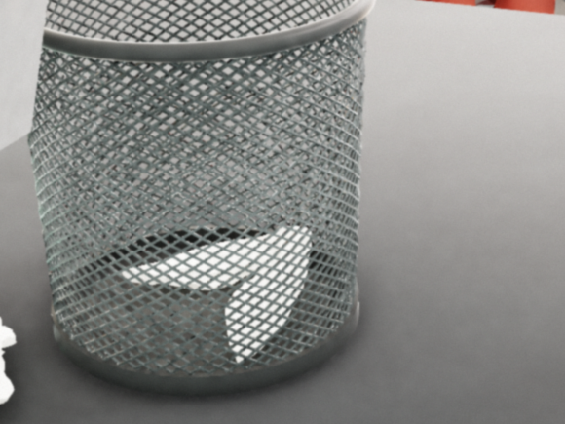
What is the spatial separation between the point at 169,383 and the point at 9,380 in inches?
1.56

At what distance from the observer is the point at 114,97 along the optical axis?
373 millimetres

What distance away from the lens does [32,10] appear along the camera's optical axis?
0.864ft

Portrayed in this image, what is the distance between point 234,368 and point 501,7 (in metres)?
0.712

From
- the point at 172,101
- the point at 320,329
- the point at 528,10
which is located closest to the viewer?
the point at 172,101

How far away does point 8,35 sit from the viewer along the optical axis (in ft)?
0.842

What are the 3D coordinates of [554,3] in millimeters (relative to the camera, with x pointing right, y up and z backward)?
(194, 148, -945)

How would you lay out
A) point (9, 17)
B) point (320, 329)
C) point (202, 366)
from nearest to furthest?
point (9, 17), point (202, 366), point (320, 329)

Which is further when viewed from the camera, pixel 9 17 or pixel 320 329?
pixel 320 329

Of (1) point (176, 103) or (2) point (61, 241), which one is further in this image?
(2) point (61, 241)

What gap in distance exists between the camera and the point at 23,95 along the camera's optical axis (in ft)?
0.891

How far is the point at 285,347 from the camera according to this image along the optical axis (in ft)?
1.130

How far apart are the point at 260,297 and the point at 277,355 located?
0.059 feet

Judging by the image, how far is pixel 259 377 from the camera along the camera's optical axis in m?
0.328

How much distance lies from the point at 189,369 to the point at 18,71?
4.00 inches

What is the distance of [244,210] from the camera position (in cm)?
30.6

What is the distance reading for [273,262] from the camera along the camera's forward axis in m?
0.379

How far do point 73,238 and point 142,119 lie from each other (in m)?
0.042

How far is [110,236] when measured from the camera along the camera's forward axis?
31.2 centimetres

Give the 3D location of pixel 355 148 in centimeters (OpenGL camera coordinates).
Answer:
(1.8, 1.6, -32.9)

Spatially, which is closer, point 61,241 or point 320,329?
point 61,241

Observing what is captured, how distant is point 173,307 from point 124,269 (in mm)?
52

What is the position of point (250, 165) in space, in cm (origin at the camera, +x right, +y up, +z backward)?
(-0.7, 1.1, -30.2)
